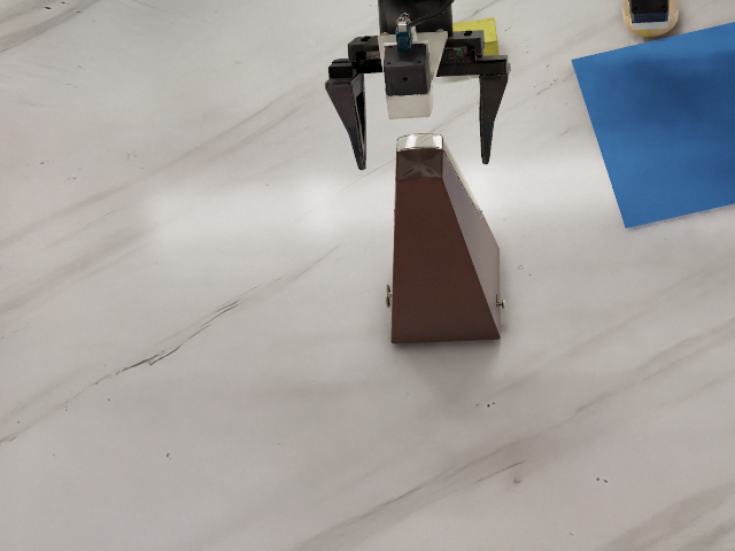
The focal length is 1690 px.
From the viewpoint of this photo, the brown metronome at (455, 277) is 1.36 m away.
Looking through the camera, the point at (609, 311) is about 1.43 m away.
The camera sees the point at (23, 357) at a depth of 1.49 m.
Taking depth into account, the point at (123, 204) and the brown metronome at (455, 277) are 0.36 m apart.
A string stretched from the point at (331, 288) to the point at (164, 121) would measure 0.26 m.
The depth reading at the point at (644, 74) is 1.55 m.
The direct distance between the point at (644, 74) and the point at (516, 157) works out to 0.15 m.
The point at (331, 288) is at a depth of 1.48 m.
